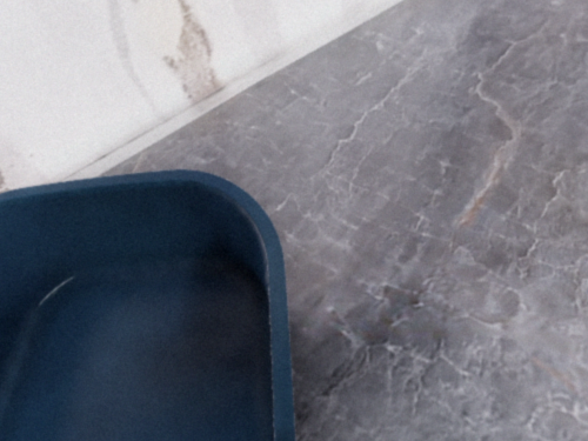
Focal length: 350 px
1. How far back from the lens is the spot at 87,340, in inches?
The camera is 7.0 in from the spot at 87,340.
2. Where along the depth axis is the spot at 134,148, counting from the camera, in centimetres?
It's 27.8 cm away.
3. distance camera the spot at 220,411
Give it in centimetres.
Roughly 15.6 cm from the viewpoint.
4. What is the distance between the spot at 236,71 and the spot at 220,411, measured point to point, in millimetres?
My estimate is 265 mm.
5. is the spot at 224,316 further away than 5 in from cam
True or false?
true
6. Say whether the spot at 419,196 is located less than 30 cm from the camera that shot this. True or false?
true
